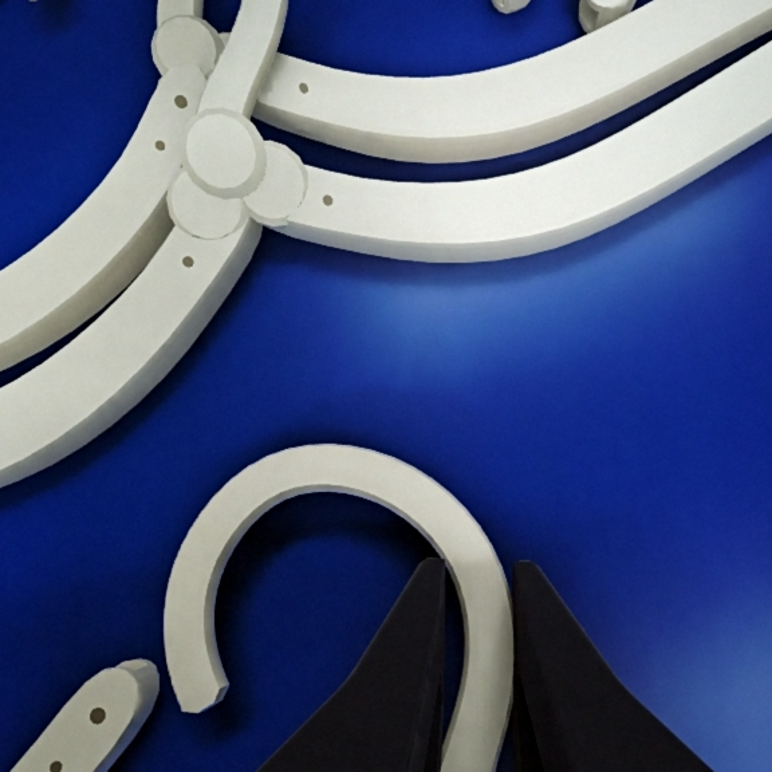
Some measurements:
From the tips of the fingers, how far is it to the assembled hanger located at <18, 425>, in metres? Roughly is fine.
approx 0.08 m

